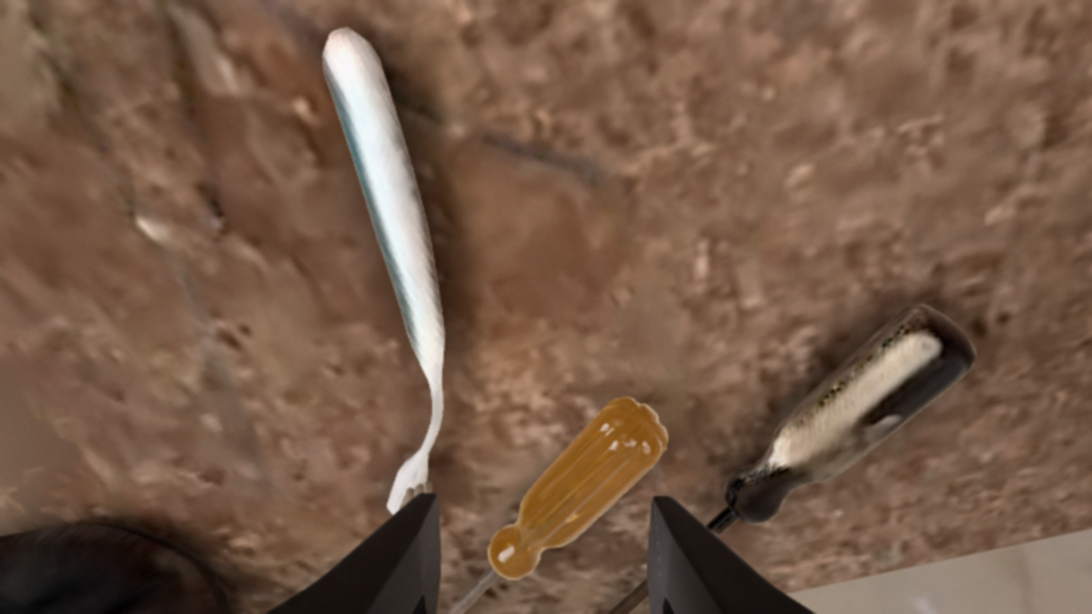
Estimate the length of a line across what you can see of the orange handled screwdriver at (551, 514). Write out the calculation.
Physical span: about 1.6 cm
Edges: (528, 491), (575, 538)
Span in pixels = sqrt((575 - 528)^2 + (538 - 491)^2) = 66 px
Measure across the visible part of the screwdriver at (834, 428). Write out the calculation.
Physical span: about 1.7 cm
Edges: (806, 396), (860, 457)
Span in pixels = sqrt((860 - 806)^2 + (457 - 396)^2) = 81 px
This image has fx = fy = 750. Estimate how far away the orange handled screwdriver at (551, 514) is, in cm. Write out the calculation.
Distance from the camera = focal length * physical span / span in pixels = 750 * 1.6 / 66 = 18.2 cm
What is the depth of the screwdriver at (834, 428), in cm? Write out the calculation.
Distance from the camera = focal length * physical span / span in pixels = 750 * 1.7 / 81 = 15.7 cm
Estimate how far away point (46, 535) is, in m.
0.200
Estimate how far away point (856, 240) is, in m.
0.156
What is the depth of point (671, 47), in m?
0.133
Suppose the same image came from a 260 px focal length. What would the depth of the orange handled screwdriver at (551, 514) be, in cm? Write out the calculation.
Distance from the camera = focal length * physical span / span in pixels = 260 * 1.6 / 66 = 6.3 cm
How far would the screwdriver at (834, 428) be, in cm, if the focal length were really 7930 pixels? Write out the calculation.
Distance from the camera = focal length * physical span / span in pixels = 7930 * 1.7 / 81 = 166.4 cm
